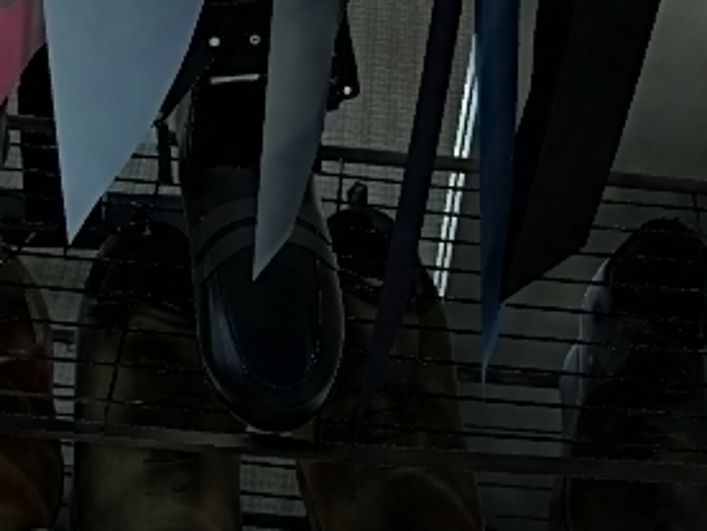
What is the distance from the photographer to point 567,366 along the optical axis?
128.0 centimetres

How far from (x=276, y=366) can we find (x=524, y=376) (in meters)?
0.402

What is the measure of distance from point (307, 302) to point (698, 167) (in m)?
0.419

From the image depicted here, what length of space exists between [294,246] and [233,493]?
211 millimetres

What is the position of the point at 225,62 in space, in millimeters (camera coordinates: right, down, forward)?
(-78, -124, 999)

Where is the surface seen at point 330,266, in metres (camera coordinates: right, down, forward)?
(-0.014, 0.001, 1.007)

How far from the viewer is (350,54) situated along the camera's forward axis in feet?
3.305

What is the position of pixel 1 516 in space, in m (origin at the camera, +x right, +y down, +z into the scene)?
(-0.233, 0.167, 1.093)

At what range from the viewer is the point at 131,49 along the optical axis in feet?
1.857

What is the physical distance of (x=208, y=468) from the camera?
1097mm

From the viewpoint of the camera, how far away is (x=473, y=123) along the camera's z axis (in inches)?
48.79

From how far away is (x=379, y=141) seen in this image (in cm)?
204.0

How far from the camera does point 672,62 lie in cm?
119.4

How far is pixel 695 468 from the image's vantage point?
0.959 metres

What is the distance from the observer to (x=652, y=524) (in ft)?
3.615
